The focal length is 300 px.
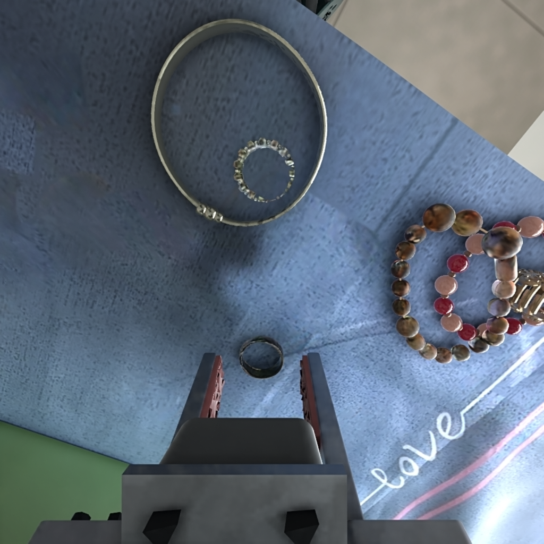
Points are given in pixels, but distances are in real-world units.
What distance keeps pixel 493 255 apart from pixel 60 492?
0.226 m

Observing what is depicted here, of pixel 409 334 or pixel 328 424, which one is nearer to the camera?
pixel 328 424

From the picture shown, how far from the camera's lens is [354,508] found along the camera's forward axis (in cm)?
7.4

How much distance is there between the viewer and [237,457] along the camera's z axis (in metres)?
0.041

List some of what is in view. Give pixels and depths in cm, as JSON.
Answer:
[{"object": "brown bead bracelet", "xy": [503, 245], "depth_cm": 10.3}, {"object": "thin metal bangle", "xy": [220, 26], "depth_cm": 8.6}, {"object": "stone set ring", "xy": [251, 147], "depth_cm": 10.3}, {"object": "metal ring", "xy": [246, 367], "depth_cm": 14.2}]

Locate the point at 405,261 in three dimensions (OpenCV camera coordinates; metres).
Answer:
(0.054, -0.004, 0.120)

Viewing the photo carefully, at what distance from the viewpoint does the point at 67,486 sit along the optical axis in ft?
0.504

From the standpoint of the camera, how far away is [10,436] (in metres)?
0.159

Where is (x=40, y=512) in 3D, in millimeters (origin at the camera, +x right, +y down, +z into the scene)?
(-110, 115, 140)

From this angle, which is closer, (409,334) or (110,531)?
(110,531)

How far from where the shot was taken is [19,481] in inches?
5.75

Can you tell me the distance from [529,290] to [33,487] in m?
0.242

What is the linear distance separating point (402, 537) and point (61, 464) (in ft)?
0.591

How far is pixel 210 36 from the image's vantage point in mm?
91

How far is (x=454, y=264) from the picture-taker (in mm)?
117

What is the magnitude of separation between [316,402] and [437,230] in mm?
76

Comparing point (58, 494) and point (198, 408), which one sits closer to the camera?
point (198, 408)

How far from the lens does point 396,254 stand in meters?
0.118
